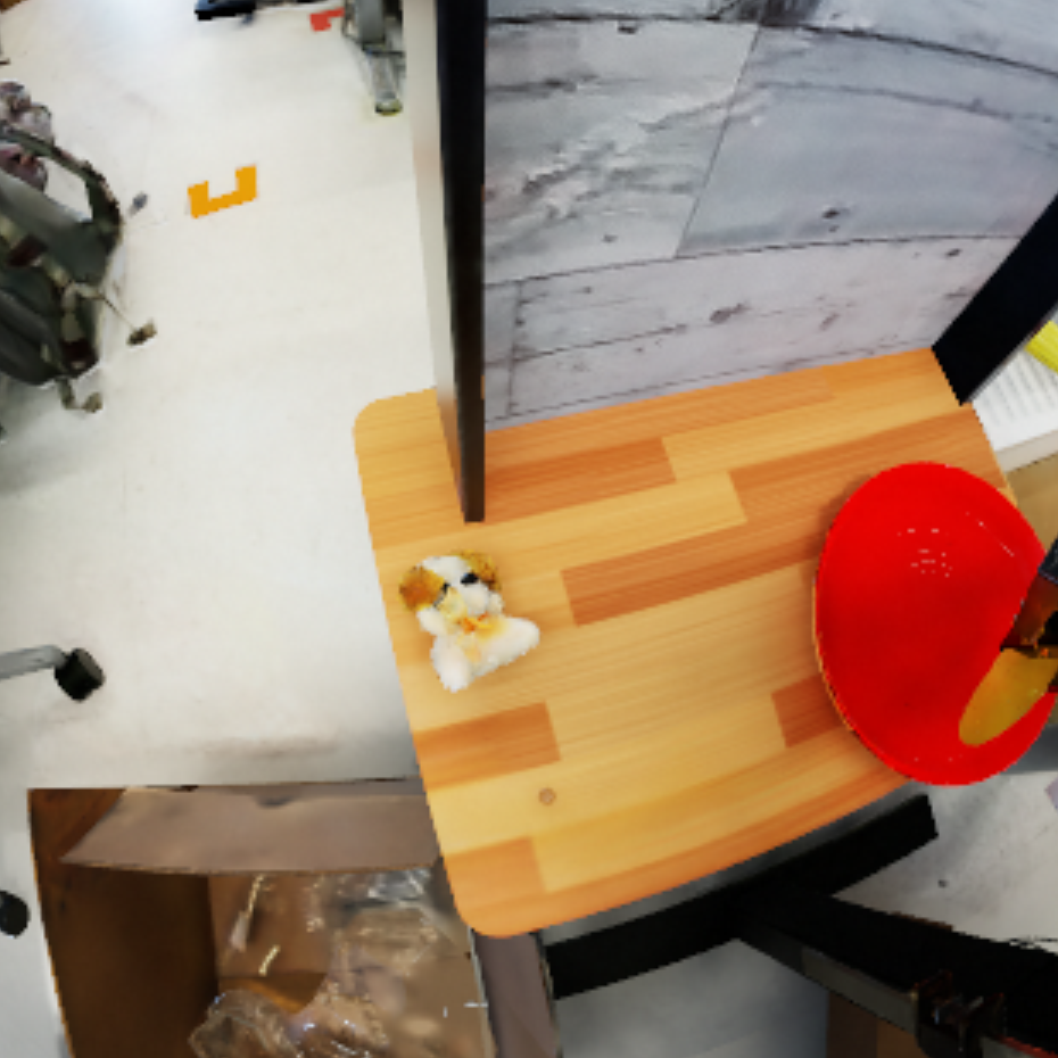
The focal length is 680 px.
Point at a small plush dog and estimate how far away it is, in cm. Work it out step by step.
Location: (452, 585)
Edges: (435, 556), (496, 668)
Apparent span = √((496 − 435)² + (668 − 556)²) = 128 px
Actual span ≈ 5.8 cm
Depth = focal length × actual span ÷ apparent span = 680 × 5.8 ÷ 128 = 30.8 cm
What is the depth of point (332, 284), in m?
1.113
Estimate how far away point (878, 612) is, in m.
0.323
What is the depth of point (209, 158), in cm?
126.2
